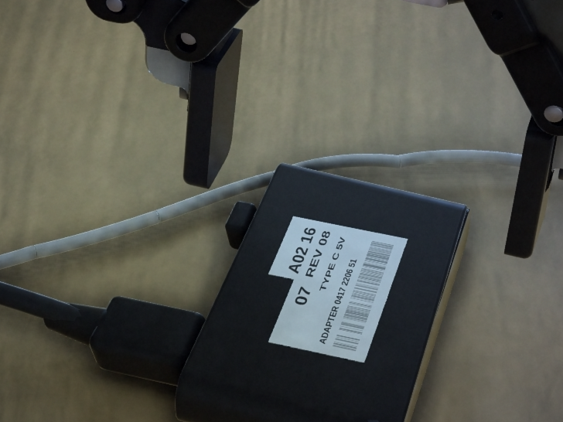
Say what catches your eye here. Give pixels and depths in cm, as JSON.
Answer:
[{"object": "black adapter", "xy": [315, 314], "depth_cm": 40.5}]

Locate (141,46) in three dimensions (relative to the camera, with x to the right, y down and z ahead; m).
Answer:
(-0.044, -0.051, 0.511)

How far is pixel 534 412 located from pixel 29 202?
0.154 meters

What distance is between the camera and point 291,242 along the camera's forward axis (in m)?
0.423

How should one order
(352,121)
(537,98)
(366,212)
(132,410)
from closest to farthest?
(537,98) < (132,410) < (366,212) < (352,121)

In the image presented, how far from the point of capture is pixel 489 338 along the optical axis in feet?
1.377

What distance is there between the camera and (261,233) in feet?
1.398

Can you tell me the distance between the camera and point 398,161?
45.7 centimetres

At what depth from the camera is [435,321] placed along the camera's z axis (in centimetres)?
40.9

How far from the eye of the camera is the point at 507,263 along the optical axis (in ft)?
1.442

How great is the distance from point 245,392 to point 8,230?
0.100 metres

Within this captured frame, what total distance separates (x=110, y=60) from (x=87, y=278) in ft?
0.310

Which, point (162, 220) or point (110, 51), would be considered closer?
point (162, 220)

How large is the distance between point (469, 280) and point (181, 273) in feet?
0.253

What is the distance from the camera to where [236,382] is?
0.389 meters

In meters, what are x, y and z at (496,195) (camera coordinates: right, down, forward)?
(0.060, -0.004, 0.459)

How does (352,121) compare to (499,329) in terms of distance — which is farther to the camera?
(352,121)

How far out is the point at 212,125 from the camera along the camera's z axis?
40.2 centimetres
